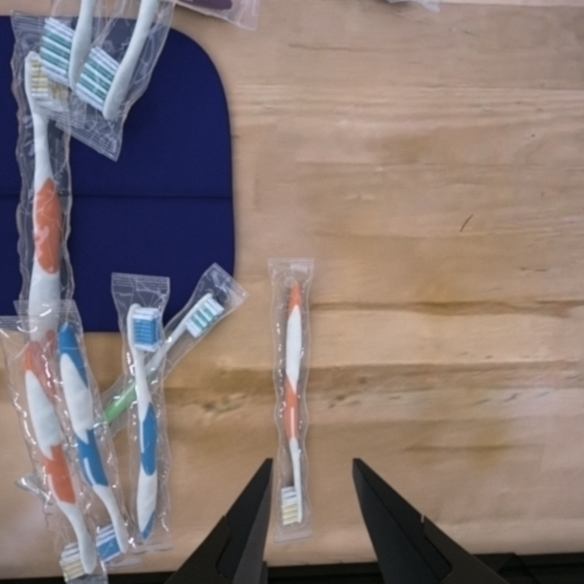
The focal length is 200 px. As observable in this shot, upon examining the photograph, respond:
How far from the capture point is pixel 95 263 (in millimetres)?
135

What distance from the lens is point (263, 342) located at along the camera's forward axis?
0.149m

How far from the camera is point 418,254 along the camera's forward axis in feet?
0.474

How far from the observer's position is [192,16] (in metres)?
0.122

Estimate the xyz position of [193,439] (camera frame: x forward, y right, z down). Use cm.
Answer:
(15.6, -7.5, 11.2)

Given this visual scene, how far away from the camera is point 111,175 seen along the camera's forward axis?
12.8 cm

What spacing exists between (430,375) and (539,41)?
0.233m

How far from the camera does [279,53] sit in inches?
4.97

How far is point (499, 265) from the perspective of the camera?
0.484ft

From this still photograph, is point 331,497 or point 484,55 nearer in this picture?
point 484,55

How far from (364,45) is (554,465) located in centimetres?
34.6

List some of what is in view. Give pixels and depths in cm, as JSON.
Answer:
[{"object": "orange toothbrush", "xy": [290, 358], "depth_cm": 13.3}, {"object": "green toothbrush", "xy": [115, 75], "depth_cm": 10.2}, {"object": "blue toothbrush", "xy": [140, 322], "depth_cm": 11.2}]

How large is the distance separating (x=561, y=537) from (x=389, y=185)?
332 mm

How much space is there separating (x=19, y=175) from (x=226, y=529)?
0.715 feet

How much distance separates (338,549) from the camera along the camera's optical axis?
17.3 centimetres

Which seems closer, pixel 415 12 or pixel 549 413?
pixel 415 12

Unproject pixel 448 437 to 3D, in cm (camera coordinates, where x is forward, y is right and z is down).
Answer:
(16.3, 12.4, 11.6)
